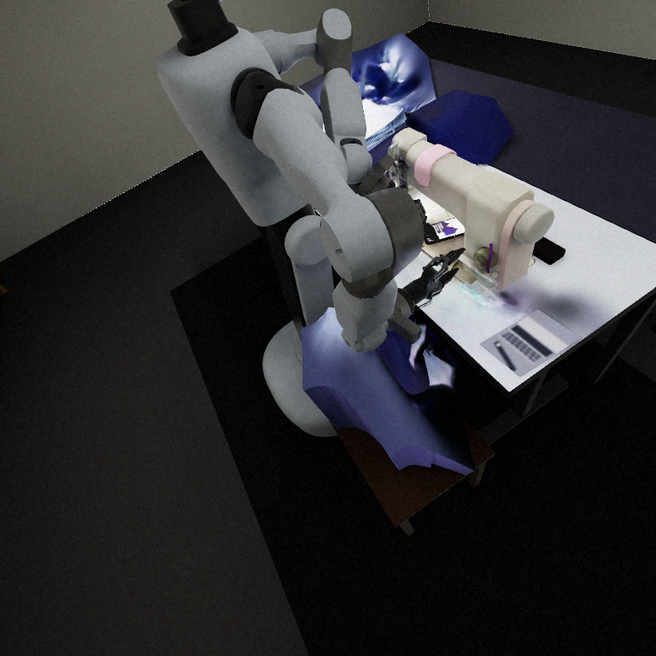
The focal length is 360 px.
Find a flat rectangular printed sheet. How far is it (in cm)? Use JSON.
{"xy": [528, 349], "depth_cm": 81.6}
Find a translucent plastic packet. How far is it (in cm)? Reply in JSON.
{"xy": [481, 292], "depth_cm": 93.5}
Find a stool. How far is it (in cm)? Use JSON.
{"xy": [382, 473], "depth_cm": 106.6}
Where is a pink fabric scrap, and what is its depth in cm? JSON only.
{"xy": [425, 158], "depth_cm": 89.6}
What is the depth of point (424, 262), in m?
1.046
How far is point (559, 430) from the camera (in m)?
1.374
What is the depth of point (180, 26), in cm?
65.0
